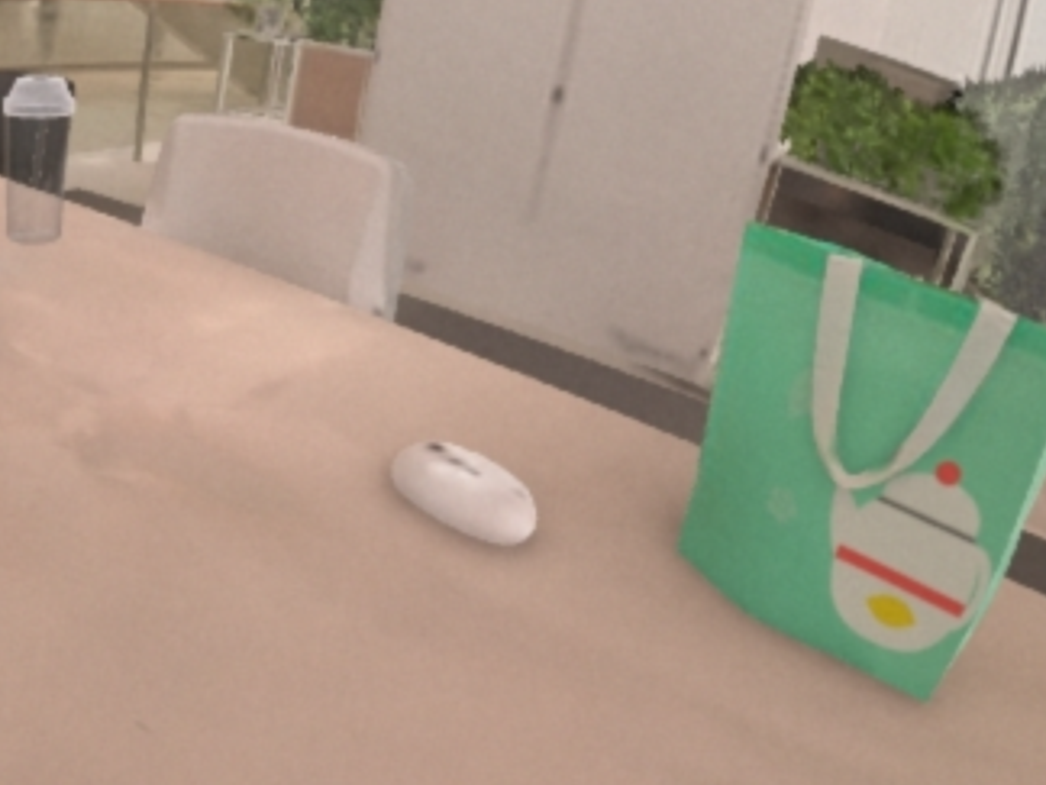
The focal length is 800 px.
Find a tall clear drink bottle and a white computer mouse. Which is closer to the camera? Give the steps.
Tall clear drink bottle: at (40, 201), depth ≈ 90.0 cm
White computer mouse: at (456, 479), depth ≈ 55.8 cm
Compare the depths: 55.8 < 90.0
Closer to the camera: white computer mouse
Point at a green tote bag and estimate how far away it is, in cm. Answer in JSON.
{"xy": [857, 521], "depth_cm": 46.7}
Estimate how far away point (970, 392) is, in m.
0.403
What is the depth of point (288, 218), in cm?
112.1
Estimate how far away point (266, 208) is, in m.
1.136
